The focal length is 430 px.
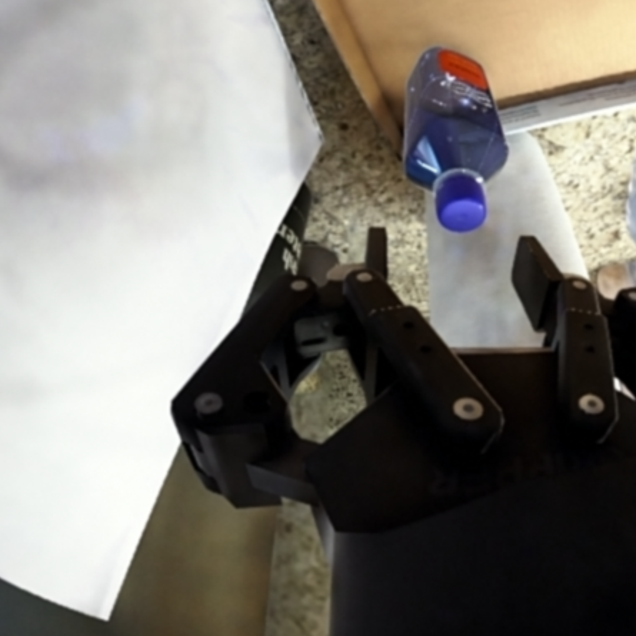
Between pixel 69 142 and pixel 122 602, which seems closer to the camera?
pixel 69 142

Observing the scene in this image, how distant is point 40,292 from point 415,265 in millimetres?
482

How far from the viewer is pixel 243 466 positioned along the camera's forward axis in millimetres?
81

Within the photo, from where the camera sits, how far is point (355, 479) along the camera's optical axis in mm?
71

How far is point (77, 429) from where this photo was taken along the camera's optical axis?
12.1cm

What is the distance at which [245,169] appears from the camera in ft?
0.715

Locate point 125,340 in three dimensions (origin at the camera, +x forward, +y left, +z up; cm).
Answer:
(14.4, 7.0, -1.0)

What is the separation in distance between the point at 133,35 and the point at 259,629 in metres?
0.649

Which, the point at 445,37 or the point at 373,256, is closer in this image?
the point at 373,256

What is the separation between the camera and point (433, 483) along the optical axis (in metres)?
0.068

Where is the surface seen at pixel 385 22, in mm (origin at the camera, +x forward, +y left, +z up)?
(282, -48, 239)

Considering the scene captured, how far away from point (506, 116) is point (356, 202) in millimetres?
194

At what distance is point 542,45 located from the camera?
0.267 metres

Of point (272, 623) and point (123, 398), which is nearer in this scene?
point (123, 398)

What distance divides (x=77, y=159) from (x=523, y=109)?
1.172ft

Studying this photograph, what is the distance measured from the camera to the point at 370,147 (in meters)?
0.398

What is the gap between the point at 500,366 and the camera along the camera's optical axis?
0.091 metres
